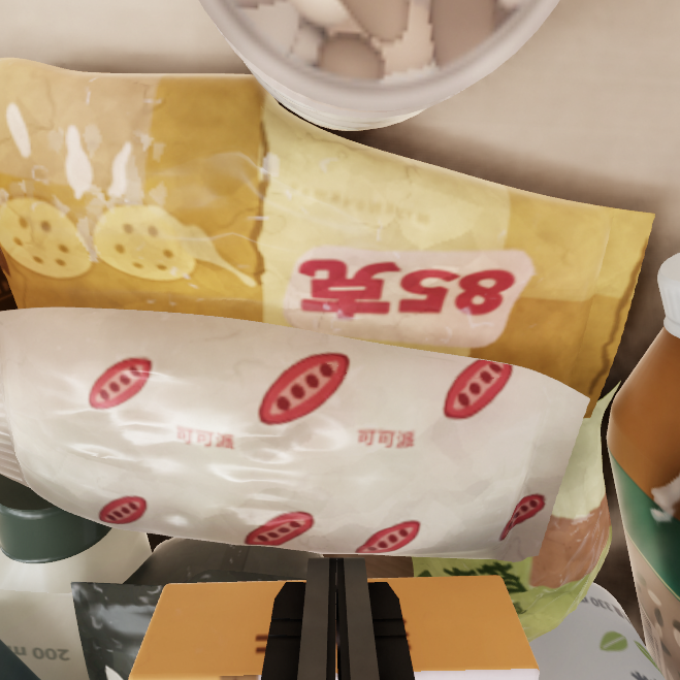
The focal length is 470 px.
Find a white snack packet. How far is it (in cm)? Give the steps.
Pixel: (67, 394)
Edges: (259, 545), (287, 327)
Span in the image = sqrt((287 - 259)^2 + (545 - 327)^2) = 220 px
Actual span: about 5.7 cm
Depth = focal length * actual span / span in the image = 470 * 5.7 / 220 = 12.2 cm
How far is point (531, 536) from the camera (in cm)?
13.9
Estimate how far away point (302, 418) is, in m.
0.11
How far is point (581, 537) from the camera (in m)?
0.14
